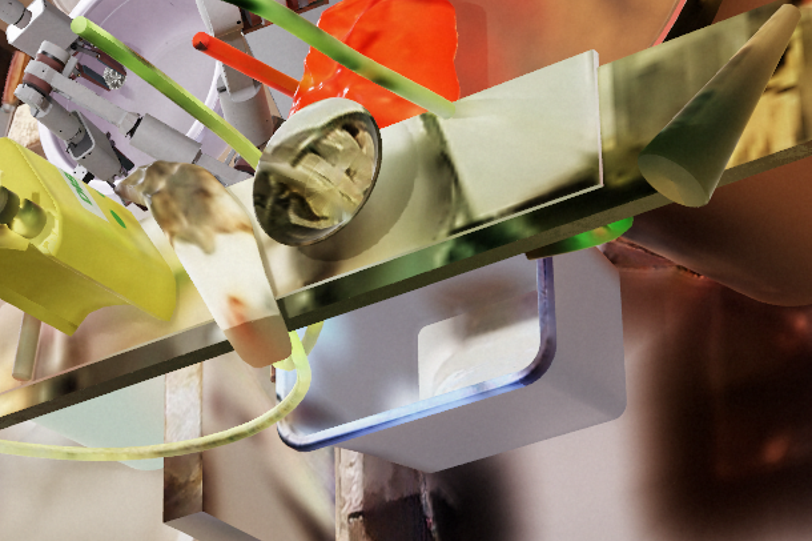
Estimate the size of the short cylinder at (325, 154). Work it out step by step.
Actual size ≈ 18.9 cm
Endpoints: (281, 243), (352, 101)
Apparent size = √((352 − 281)² + (243 − 101)²) = 159 px
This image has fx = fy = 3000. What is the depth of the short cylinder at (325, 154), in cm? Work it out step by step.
Distance from the camera = focal length × actual size / apparent size = 3000 × 18.9 / 159 = 356.6 cm
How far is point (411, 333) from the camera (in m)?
4.82
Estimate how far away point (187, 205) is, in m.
3.71
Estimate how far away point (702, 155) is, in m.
3.16
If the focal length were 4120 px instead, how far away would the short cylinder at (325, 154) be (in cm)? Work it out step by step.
Distance from the camera = focal length × actual size / apparent size = 4120 × 18.9 / 159 = 489.7 cm
